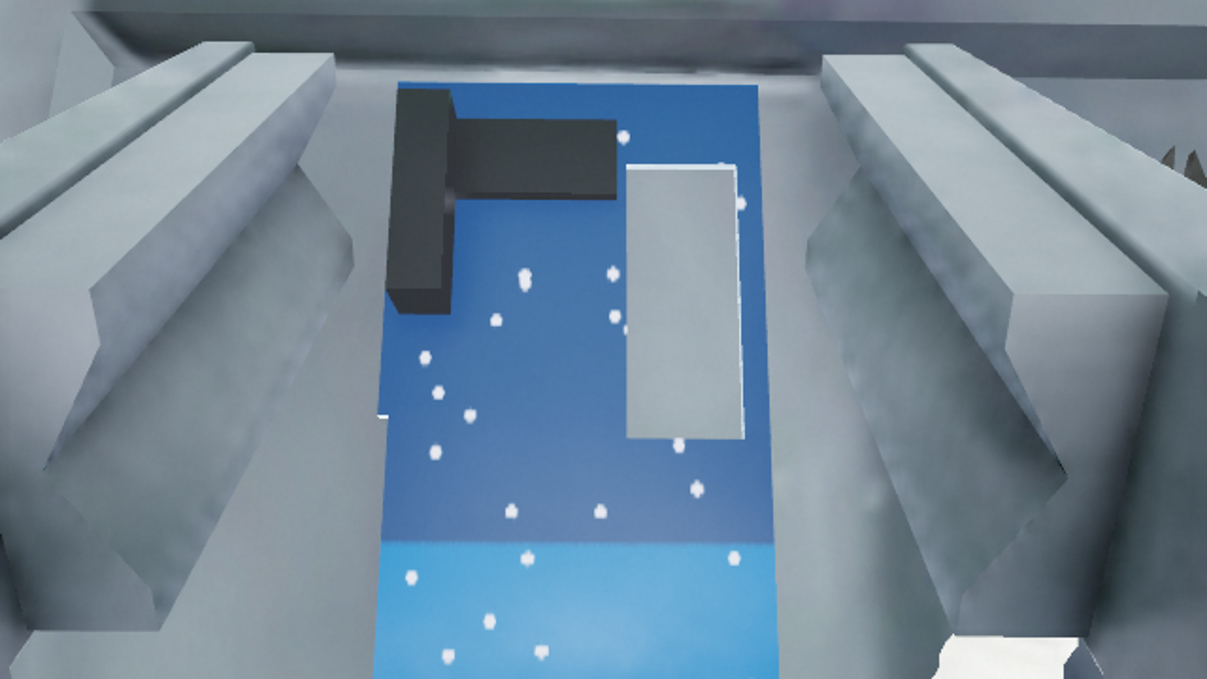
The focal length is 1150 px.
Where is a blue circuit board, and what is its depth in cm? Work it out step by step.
Position in the image: (498, 327)
Opposite edges: (379, 380), (768, 380)
Size in pixels = 768 − 379 = 389 px
Physical size ≈ 3.7 cm
Depth = focal length × physical size ÷ size in pixels = 1150 × 3.7 ÷ 389 = 10.9 cm
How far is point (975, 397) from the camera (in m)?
0.072
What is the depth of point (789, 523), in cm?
10.9
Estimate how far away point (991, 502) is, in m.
0.065
